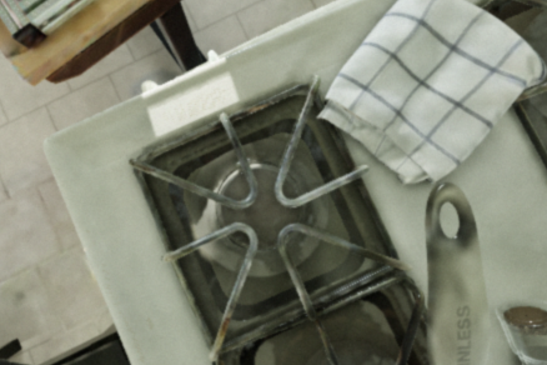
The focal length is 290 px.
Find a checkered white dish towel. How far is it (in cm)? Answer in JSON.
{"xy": [402, 93], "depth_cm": 27.8}
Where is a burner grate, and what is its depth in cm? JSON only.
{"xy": [420, 311], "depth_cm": 25.3}
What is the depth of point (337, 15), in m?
0.29
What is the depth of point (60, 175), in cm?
29.1
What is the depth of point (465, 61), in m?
0.27
